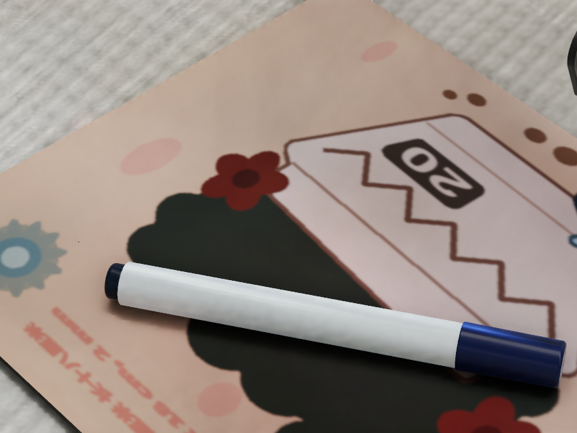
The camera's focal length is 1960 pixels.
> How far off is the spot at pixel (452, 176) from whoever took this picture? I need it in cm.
65.0 cm
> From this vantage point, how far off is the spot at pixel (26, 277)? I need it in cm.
62.1 cm
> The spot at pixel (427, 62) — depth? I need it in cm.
69.2 cm
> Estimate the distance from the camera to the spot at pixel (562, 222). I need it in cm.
63.4 cm
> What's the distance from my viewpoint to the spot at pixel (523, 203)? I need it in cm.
64.1 cm
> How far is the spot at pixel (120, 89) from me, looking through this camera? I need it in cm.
69.0 cm
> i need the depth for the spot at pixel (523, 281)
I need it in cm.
61.6 cm
